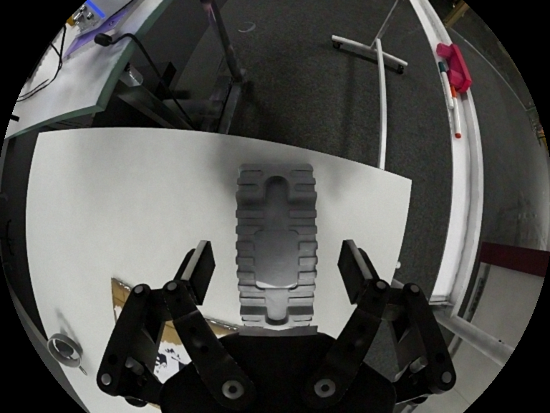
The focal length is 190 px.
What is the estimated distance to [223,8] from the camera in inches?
36.63

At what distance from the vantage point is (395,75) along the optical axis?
91.7 cm

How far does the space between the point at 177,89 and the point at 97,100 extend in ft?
3.288

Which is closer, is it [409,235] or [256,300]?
[256,300]

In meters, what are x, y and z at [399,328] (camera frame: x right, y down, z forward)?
(0.066, 0.064, 0.073)

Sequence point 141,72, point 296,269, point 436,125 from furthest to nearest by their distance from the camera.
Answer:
1. point 436,125
2. point 141,72
3. point 296,269

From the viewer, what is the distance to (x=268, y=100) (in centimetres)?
91.5

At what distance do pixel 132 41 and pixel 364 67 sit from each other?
1.269m

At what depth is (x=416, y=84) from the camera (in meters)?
0.917

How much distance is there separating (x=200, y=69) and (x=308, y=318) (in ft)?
4.308

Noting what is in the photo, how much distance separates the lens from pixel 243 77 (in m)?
0.829

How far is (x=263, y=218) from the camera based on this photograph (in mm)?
126

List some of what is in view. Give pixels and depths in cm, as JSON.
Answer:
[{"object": "pink block", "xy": [451, 79], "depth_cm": 22.3}, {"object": "mobile whiteboard", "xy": [465, 247], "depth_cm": 23.3}, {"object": "white marker", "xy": [457, 129], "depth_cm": 23.5}]

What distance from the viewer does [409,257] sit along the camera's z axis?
2.956 feet

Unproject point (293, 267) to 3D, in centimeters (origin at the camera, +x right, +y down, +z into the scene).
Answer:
(1.2, 4.0, 12.3)

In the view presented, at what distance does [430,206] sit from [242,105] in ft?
4.086

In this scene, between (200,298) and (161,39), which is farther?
(161,39)

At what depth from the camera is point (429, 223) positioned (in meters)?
0.903
